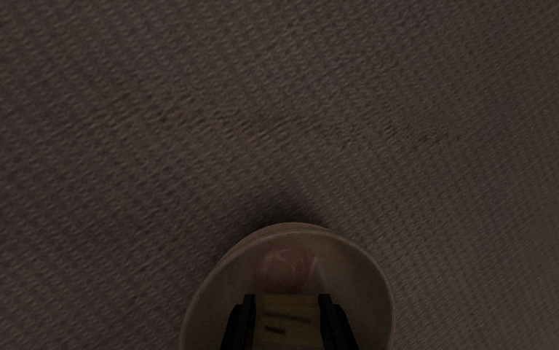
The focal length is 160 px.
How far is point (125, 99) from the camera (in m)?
0.12
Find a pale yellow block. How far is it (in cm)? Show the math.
Pixel: (285, 322)
Endpoints: (255, 318), (320, 321)
Span in pixels = √((320 − 255)² + (321 − 318)²) = 65 px
Physical span ≈ 4.3 cm
Depth = focal length × physical span ÷ span in pixels = 160 × 4.3 ÷ 65 = 10.6 cm
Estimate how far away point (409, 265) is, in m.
0.16
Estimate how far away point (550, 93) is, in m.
0.17
